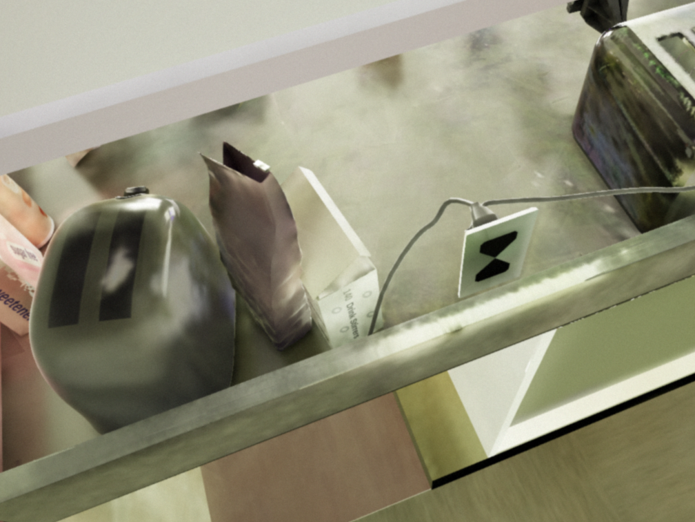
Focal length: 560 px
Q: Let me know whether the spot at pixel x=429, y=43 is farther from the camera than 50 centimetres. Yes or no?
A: no
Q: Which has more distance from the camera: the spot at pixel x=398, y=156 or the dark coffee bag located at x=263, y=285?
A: spot at pixel x=398, y=156
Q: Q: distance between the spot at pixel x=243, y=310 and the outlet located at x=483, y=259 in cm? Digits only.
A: 36.1
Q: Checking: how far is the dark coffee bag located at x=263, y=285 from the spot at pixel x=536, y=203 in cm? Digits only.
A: 41.6
